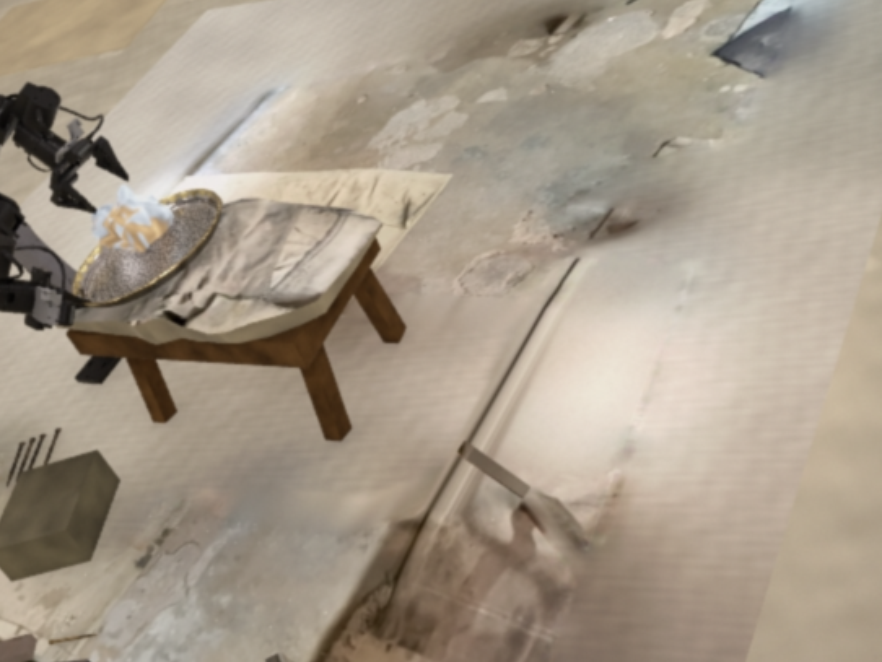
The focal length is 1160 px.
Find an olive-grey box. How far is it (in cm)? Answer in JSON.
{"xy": [44, 516], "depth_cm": 199.3}
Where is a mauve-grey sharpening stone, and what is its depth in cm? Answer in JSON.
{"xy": [5, 657], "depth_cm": 186.8}
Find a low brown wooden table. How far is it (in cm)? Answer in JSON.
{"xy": [144, 365], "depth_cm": 213.4}
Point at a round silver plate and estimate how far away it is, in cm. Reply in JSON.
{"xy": [186, 241], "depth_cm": 204.5}
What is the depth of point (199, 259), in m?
1.98
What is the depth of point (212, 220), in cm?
205.8
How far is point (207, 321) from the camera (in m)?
1.86
